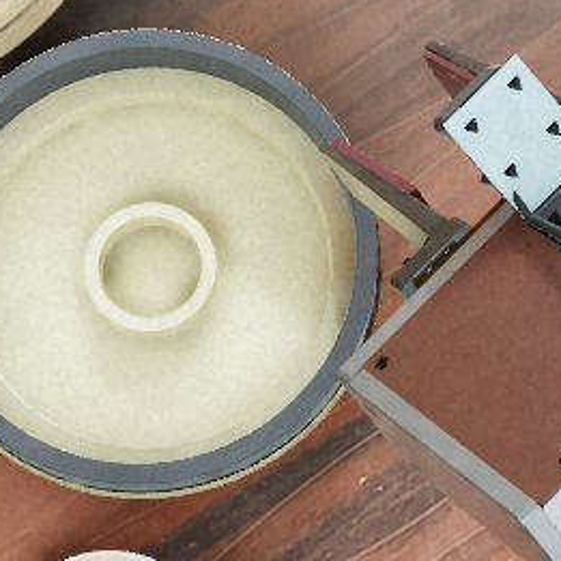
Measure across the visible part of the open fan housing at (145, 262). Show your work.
Physical size: about 15.5 cm
Endpoints: (145, 30), (145, 498)
Size in pixels = 498 - 30 = 468 px
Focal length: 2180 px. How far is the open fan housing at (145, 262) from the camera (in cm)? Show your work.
Distance from the camera = focal length * physical size / size in pixels = 2180 * 15.5 / 468 = 72.2 cm
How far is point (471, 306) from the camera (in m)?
0.557
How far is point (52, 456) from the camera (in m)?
0.688
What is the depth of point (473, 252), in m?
0.570
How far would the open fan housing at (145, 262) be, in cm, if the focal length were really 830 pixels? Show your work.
Distance from the camera = focal length * physical size / size in pixels = 830 * 15.5 / 468 = 27.5 cm
